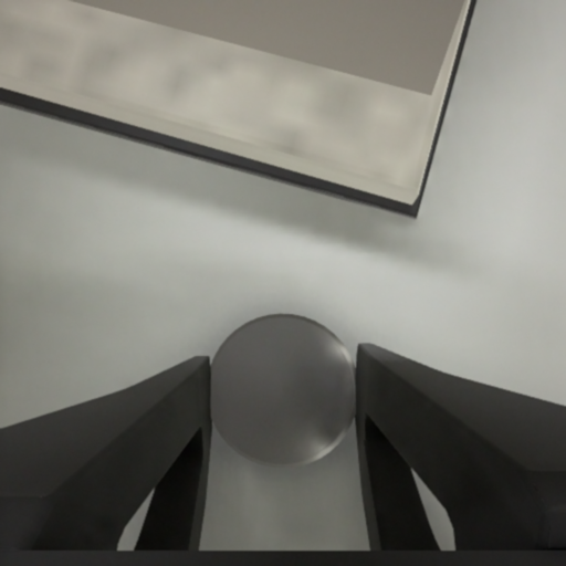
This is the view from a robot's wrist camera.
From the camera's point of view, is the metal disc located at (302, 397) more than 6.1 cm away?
Yes.
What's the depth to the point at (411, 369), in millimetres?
~89 mm.
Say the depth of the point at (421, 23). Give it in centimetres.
~10 cm.
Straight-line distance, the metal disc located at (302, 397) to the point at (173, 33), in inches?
~3 in.
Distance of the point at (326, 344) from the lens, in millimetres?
~123 mm.
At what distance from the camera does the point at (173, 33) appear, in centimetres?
~13 cm.
